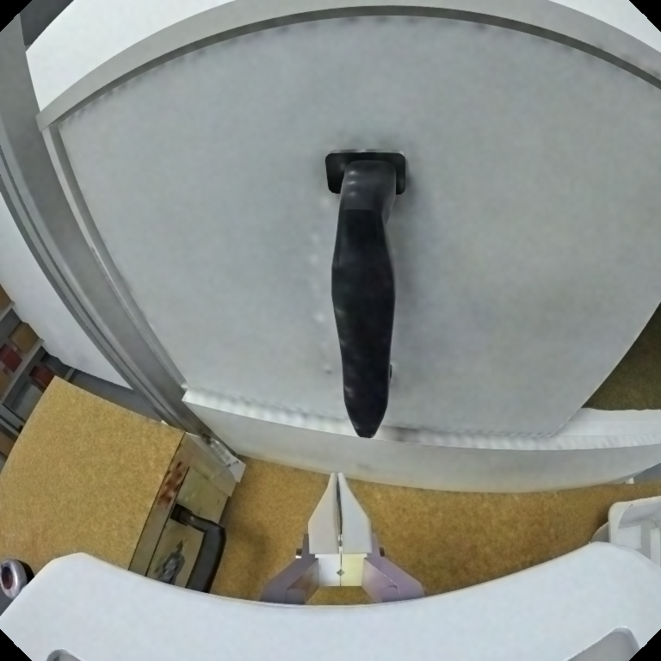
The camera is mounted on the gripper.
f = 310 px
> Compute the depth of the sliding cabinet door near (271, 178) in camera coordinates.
~0.162 metres
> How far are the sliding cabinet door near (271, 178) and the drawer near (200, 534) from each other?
~0.530 metres
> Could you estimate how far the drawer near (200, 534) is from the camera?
~0.405 metres
